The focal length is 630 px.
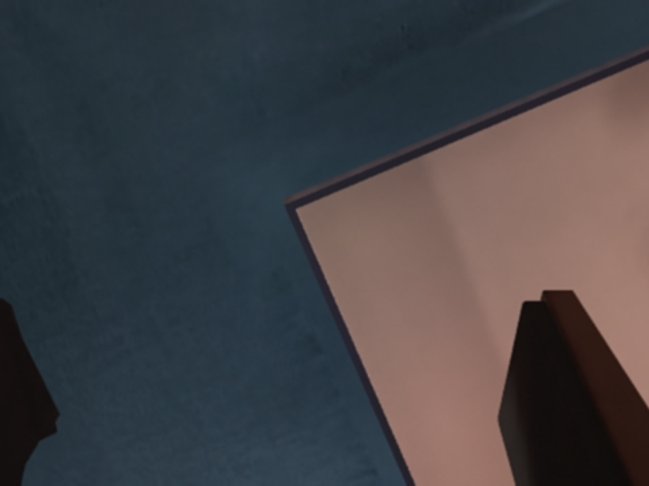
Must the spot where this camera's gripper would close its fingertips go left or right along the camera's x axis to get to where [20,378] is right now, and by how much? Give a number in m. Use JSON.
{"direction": "left", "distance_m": 0.037}

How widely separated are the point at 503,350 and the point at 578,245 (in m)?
0.032

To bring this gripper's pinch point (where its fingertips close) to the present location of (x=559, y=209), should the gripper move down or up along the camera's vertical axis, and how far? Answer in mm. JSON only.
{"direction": "up", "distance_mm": 26}

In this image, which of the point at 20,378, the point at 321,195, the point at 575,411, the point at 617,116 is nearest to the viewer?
the point at 575,411

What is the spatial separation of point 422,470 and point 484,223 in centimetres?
6.4

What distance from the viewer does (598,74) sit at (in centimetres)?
12.0

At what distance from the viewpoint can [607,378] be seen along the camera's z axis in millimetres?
74

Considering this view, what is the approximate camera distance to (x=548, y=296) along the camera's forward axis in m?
0.087

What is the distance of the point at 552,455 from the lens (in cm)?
7.6

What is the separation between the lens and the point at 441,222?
0.152 metres

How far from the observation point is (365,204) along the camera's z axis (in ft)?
0.493

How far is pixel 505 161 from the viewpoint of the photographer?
5.96 inches

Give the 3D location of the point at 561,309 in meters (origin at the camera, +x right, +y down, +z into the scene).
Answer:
(0.032, 0.009, 0.085)

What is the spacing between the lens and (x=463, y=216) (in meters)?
0.152

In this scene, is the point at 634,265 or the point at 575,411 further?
the point at 634,265

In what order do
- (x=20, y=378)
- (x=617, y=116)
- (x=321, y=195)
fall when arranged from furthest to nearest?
(x=617, y=116), (x=321, y=195), (x=20, y=378)

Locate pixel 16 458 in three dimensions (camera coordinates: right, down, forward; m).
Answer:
(-0.045, 0.031, 0.092)

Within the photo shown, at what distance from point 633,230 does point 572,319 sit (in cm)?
8.5

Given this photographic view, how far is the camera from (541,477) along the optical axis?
3.17 inches

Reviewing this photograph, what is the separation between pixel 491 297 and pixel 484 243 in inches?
0.53

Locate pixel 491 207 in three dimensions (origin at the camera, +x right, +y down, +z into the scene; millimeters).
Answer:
(40, -9, 152)

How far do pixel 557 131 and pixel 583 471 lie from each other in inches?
4.04

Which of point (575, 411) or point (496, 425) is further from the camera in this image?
point (496, 425)

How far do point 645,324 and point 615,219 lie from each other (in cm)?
2.8

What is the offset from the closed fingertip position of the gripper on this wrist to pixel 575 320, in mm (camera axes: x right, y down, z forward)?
(41, -8, -13)

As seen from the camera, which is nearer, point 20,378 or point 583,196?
point 20,378

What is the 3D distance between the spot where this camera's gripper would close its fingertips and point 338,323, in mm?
28
